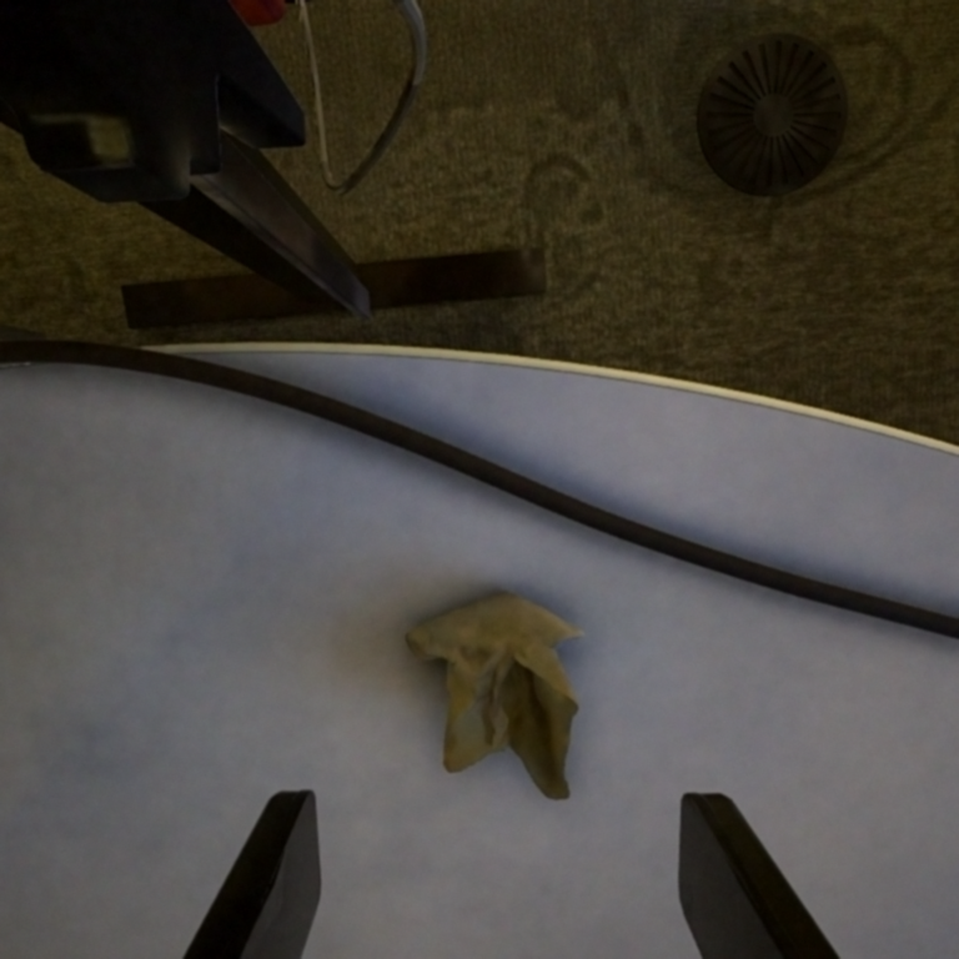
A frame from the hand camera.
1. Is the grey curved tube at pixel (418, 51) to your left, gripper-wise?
Yes
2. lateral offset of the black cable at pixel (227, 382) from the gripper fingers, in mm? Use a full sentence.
The left/right displacement of the black cable at pixel (227, 382) relative to the tool tip is 68 mm left.
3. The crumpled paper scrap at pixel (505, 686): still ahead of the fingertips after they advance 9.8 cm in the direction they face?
No
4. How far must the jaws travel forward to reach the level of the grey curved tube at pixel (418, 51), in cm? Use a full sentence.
The axial distance from the jaws to the grey curved tube at pixel (418, 51) is 9.6 cm.
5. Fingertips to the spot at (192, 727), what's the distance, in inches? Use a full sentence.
Measured from the fingertips, the spot at (192, 727) is 4.5 in away.
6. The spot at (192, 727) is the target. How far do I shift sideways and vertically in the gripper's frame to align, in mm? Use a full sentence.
In the tool frame, pointing the fingers straight at the spot at (192, 727) calls for a shift of 91 mm left and 25 mm down.
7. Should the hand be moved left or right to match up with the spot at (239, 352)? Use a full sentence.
For alignment with the spot at (239, 352), the direction of travel is left.
